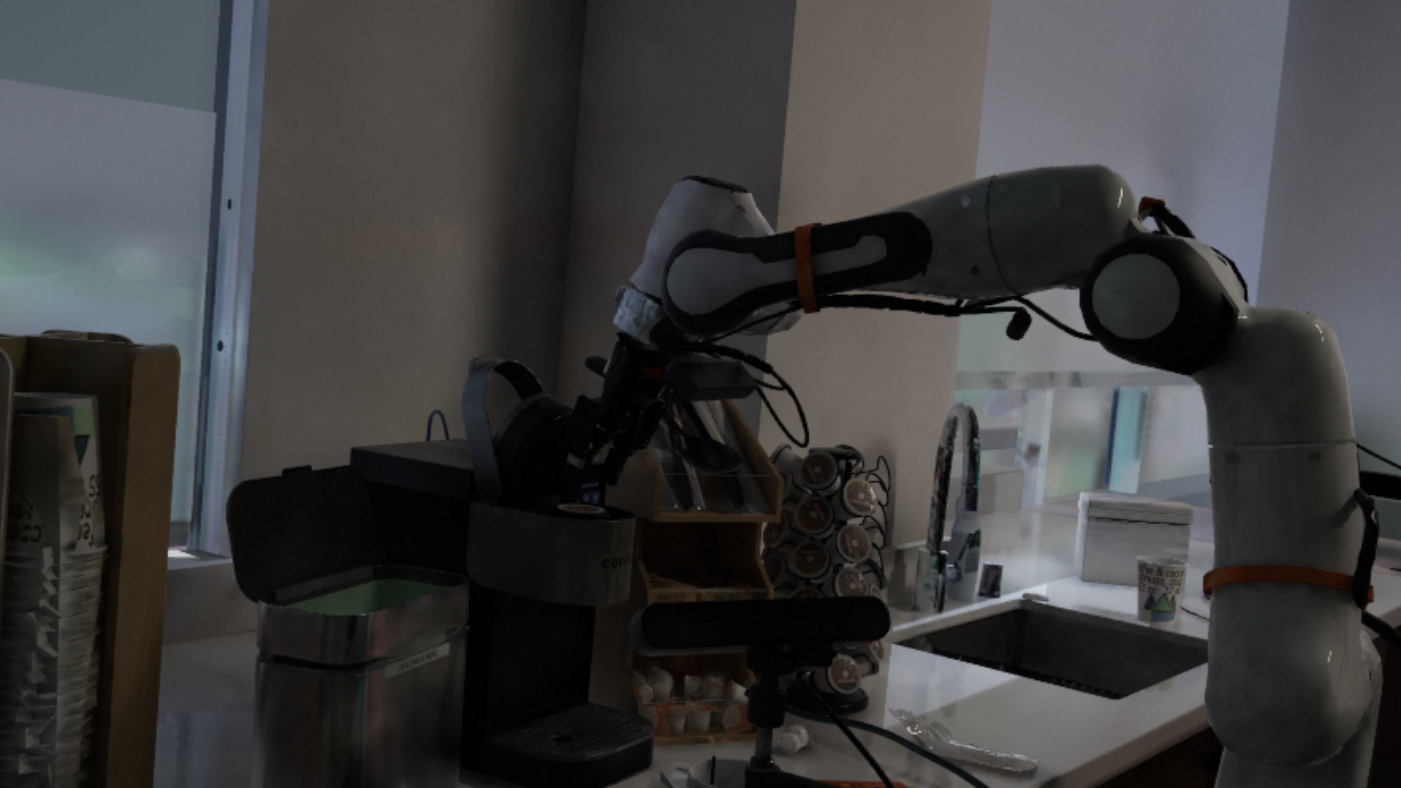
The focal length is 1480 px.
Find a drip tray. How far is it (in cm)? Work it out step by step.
Location: (589, 777)
Edge pixels: (479, 769), (652, 763)
Apparent size = sqrt((652 - 479)**2 + (769 - 763)**2) = 173 px
Physical size ~ 19.5 cm
Depth = focal length * physical size / apparent size = 1480 * 19.5 / 173 = 166.8 cm
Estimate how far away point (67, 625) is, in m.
1.06
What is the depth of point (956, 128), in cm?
264.9
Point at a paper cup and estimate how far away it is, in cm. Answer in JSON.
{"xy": [698, 772], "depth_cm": 130.9}
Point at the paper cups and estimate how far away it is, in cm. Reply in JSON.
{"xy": [57, 676], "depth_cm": 105.9}
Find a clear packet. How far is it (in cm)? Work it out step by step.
Location: (937, 733)
Edge pixels: (904, 725), (1028, 775)
Apparent size = sqrt((1028 - 904)**2 + (775 - 725)**2) = 134 px
Physical size ~ 15.3 cm
Depth = focal length * physical size / apparent size = 1480 * 15.3 / 134 = 169.0 cm
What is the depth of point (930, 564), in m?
2.56
